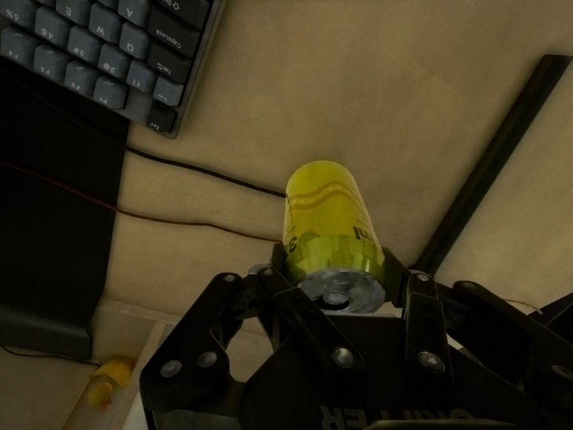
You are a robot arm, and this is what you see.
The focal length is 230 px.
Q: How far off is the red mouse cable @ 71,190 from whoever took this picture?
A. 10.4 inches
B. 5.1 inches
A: A
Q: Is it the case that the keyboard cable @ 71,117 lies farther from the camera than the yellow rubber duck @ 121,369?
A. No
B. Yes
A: A
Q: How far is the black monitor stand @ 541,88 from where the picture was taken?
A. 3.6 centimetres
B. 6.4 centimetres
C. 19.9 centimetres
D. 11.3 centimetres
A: C
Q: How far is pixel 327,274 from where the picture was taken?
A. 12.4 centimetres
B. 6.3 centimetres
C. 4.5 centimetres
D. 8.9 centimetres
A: A
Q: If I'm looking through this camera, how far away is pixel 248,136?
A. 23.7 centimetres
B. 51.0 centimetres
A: A
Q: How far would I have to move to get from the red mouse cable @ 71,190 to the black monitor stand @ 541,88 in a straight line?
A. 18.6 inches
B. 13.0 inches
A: A
